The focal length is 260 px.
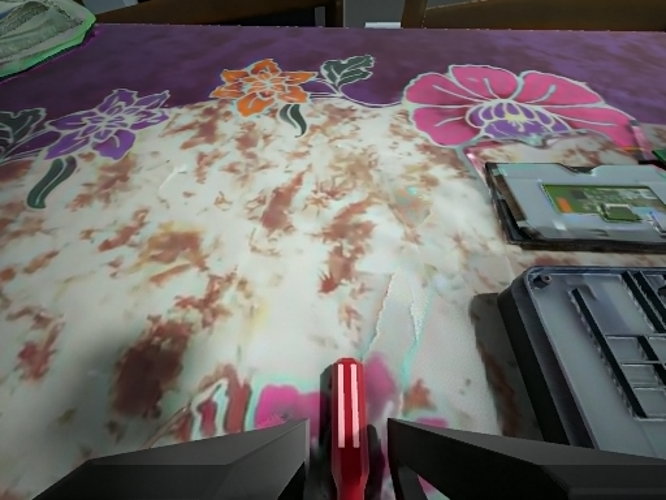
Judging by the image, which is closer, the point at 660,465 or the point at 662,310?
the point at 660,465

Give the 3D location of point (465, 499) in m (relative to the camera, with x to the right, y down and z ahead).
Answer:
(0.022, 0.041, 0.042)

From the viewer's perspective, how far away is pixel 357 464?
0.279 ft

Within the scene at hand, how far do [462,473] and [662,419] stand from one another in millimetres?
98

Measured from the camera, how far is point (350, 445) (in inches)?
3.47

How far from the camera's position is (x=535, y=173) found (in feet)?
0.550

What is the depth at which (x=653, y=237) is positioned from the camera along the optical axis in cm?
13.7

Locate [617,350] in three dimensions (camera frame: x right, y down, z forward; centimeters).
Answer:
(10.6, 3.8, 9.6)

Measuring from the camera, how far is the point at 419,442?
0.061 meters

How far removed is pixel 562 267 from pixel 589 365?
0.128 ft

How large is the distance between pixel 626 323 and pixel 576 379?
0.117 ft

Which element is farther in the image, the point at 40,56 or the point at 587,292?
the point at 40,56

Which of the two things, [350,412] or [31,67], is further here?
[31,67]

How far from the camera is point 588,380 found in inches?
3.58

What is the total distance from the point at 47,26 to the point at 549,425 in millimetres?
532

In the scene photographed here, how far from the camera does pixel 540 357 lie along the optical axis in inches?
3.88

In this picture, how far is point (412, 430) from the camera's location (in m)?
0.065

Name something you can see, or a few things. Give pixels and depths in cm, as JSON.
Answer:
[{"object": "red handled screwdriver", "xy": [349, 432], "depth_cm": 9.0}]
